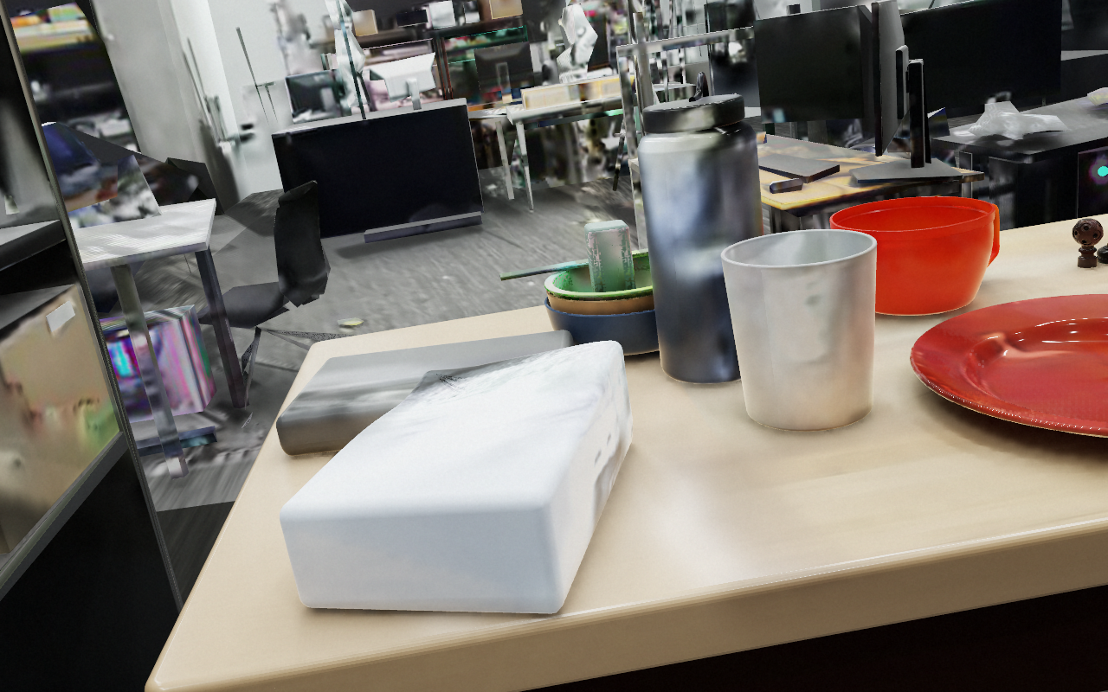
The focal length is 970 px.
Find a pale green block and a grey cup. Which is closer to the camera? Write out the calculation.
Pale green block: pixel (610, 252), depth ≈ 82.9 cm
Grey cup: pixel (796, 328), depth ≈ 61.9 cm
Depths: 61.9 < 82.9
Closer: grey cup
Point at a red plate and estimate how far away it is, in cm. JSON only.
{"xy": [1018, 375], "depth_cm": 67.8}
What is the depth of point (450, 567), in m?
0.484
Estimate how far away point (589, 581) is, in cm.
50.9
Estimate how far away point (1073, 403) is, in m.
0.622
